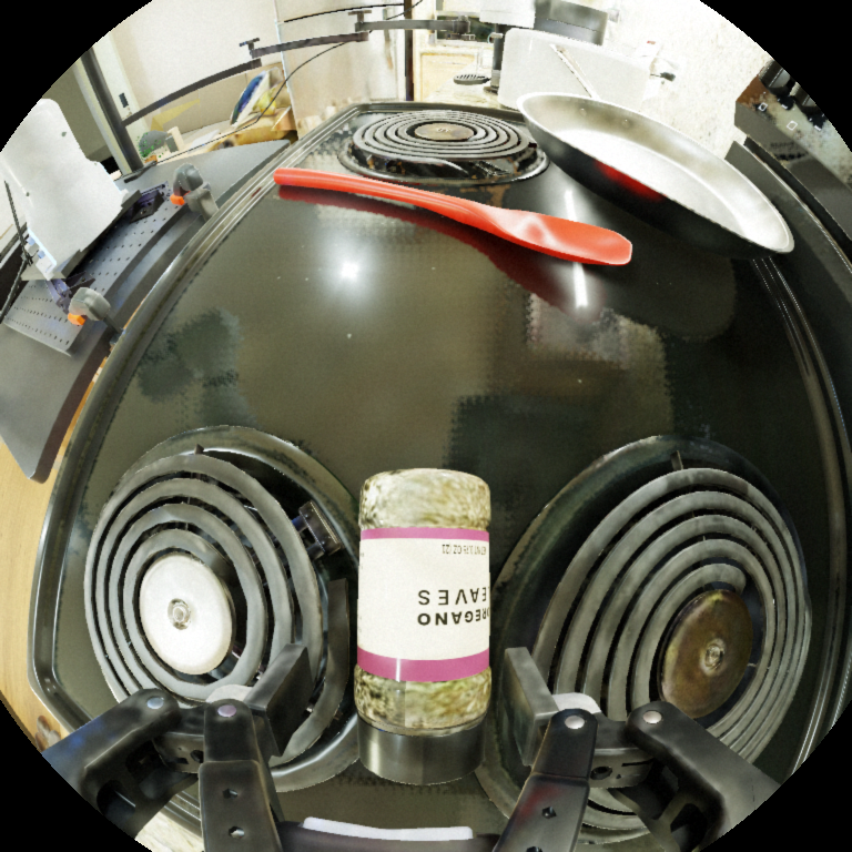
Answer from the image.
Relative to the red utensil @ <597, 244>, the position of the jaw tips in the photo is lower.
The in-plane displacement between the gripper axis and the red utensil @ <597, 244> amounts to 12.2 cm to the right and 21.2 cm up.
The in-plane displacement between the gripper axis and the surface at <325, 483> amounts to 3.6 cm to the left and 6.3 cm up.
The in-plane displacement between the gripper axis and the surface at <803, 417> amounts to 30.4 cm to the right and 9.5 cm up.
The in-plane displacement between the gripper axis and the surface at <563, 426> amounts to 7.2 cm to the right and 8.8 cm up.
